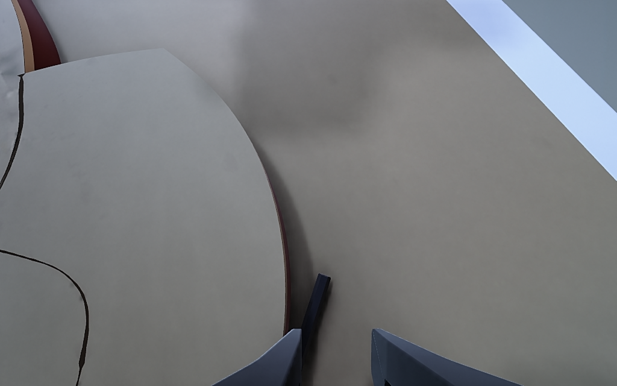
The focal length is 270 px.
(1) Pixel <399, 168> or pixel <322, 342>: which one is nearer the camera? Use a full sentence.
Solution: Comparing how far pixel <399, 168> and pixel <322, 342> are from the camera, the nearer is pixel <322, 342>.
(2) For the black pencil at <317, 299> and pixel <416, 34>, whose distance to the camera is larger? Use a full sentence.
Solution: Of the black pencil at <317, 299> and pixel <416, 34>, the more distant from the viewpoint is pixel <416, 34>.
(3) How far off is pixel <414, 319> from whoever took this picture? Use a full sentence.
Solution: In this image, the depth of pixel <414, 319> is roughly 14 centimeters.
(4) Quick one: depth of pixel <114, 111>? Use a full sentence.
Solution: Pixel <114, 111> has a depth from the camera of 15 centimeters.
